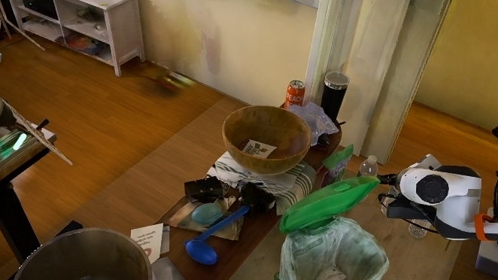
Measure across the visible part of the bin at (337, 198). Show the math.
Actual size ≈ 28.6 cm
Opposite edges: (279, 230), (379, 180)
Size in pixels = √((379 - 279)² + (230 - 180)²) = 112 px
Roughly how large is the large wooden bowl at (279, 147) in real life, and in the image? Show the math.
Actual size ≈ 27.7 cm
Opposite edges: (223, 140), (312, 140)
Size in pixels = 312 - 223 = 89 px
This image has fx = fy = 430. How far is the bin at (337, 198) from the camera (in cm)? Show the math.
Depth = focal length × actual size / size in pixels = 430 × 28.6 / 112 = 109.8 cm
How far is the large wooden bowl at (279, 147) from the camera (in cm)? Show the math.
Depth = focal length × actual size / size in pixels = 430 × 27.7 / 89 = 133.8 cm
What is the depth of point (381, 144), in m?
2.921
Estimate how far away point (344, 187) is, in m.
1.051
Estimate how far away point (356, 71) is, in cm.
270.2
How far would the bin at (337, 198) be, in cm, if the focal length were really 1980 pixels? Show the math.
Depth = focal length × actual size / size in pixels = 1980 × 28.6 / 112 = 505.6 cm
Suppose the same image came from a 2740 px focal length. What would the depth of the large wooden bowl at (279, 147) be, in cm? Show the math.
Depth = focal length × actual size / size in pixels = 2740 × 27.7 / 89 = 852.8 cm
